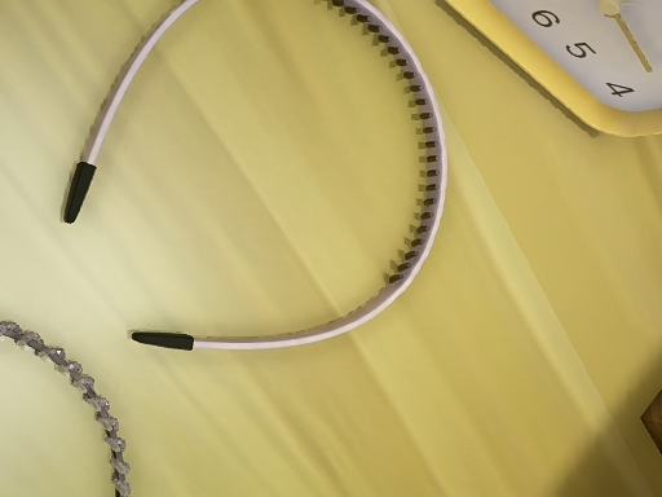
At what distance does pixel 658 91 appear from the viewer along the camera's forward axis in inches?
13.08

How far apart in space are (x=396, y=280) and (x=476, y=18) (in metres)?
0.115

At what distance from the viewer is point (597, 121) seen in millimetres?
359

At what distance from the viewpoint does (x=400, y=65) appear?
30.6 cm

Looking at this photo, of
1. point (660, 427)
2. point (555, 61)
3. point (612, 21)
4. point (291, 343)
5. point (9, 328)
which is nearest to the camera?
point (9, 328)

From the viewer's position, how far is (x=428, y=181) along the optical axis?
321mm

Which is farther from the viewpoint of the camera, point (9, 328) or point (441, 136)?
point (441, 136)

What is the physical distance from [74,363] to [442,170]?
0.159m

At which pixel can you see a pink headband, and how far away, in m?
(432, 139), 0.317 m

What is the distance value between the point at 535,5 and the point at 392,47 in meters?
0.063

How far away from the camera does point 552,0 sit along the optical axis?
30.6cm

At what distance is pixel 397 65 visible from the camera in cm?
30.8

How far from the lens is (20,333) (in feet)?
0.789

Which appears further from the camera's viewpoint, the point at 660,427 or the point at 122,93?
the point at 660,427

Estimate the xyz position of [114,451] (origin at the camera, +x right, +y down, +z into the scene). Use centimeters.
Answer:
(-7.2, 6.7, 25.6)

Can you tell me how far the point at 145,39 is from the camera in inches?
10.20

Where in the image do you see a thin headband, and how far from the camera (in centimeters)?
[111,439], 25.4 centimeters

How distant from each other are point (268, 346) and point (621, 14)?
0.602ft

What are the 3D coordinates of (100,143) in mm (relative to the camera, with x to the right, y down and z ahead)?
(-73, -33, 246)
